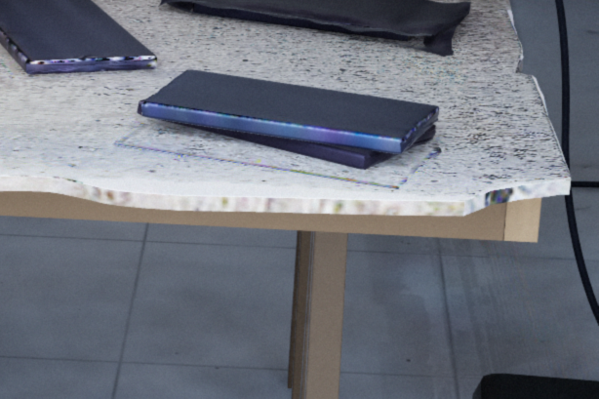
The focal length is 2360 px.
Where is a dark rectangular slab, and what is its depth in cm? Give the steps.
Position in the image: (191, 100)
Edges: (157, 91), (425, 131)
Span in pixels = sqrt((425 - 157)^2 + (131 - 91)^2) = 271 px
Actual span: about 32.2 cm
Depth = focal length * actual span / span in pixels = 2360 * 32.2 / 271 = 280.4 cm
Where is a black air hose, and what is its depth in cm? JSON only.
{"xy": [566, 92], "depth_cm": 405.5}
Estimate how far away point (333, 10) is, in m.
3.264
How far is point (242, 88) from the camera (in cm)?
280.1
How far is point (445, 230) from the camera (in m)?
2.738
